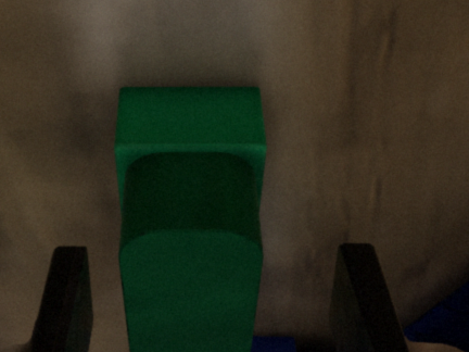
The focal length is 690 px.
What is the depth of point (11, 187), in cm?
17.7
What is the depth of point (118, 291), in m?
0.211
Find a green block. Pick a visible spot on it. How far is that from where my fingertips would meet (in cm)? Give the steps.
Where the fingertips would meet: pixel (210, 276), depth: about 15.7 cm
Green block: pixel (207, 164), depth: about 13.8 cm
Ahead = object depth - fingertip depth = 13.8 - 15.7 = -1.9 cm
Right of the fingertips: about -0.1 cm
Down from the fingertips: about -2.5 cm
Distance = sqrt(ahead^2 + right^2 + down^2) = sqrt((-1.9)^2 + (-0.1)^2 + (-2.5)^2) = 3.1 cm
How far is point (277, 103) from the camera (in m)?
0.156
